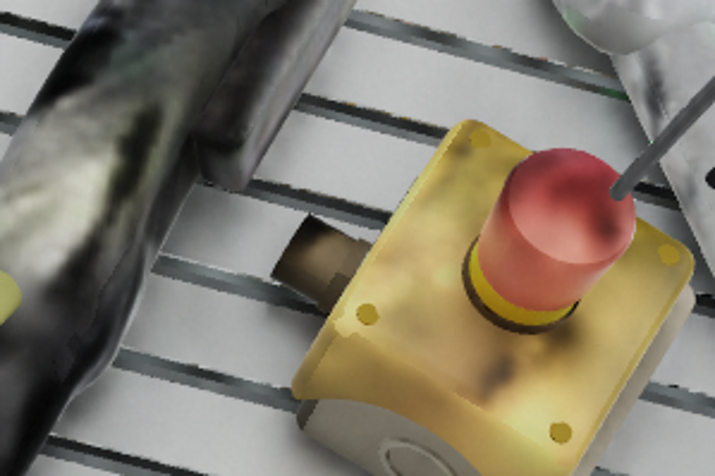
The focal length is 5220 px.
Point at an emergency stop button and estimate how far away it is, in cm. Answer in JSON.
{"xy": [496, 355], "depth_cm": 132.1}
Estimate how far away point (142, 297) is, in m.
1.35
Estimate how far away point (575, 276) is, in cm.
129.2
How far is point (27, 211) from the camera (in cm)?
132.1
